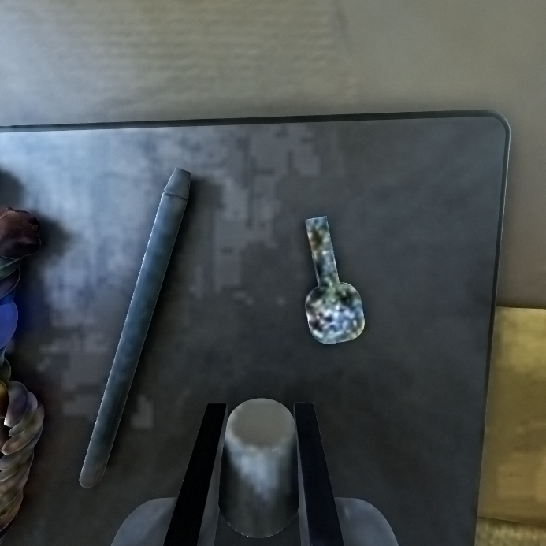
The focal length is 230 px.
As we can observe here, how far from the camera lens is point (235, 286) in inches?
4.01

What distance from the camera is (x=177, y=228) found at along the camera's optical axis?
0.290ft

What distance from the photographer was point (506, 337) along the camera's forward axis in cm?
12.4

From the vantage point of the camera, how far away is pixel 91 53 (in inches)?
3.35

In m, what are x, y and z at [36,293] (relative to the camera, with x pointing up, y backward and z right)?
(-0.005, -0.103, -0.103)

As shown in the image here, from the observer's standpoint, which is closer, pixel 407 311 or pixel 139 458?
pixel 407 311

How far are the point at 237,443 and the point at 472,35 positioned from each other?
18.2 centimetres

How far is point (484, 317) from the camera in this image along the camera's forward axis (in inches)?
4.19

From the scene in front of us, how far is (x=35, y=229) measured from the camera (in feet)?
0.300

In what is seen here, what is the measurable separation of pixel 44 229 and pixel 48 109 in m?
0.059

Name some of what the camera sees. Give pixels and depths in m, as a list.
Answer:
- pen (146, 303): 0.095 m
- small tube cap (248, 458): 0.076 m
- patterned key (330, 326): 0.104 m

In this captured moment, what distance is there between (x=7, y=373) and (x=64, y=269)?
5.3 centimetres

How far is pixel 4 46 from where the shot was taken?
0.084 meters

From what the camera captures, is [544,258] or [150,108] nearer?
[150,108]

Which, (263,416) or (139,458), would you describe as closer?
(263,416)

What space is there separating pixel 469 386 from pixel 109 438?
0.520 feet

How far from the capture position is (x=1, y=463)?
117mm

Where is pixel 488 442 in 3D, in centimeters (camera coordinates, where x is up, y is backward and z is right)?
(-7.9, -14.3, 11.0)
